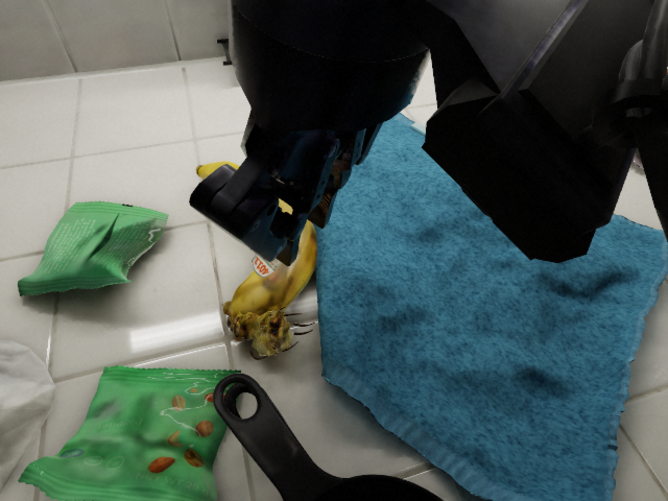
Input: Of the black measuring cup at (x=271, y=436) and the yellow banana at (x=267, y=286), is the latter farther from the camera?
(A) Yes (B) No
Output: (A) Yes
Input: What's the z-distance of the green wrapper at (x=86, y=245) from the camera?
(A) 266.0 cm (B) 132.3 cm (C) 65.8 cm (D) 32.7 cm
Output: (D) 32.7 cm
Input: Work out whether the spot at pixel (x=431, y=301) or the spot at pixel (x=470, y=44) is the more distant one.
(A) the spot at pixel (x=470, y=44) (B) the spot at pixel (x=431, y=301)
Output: (B) the spot at pixel (x=431, y=301)
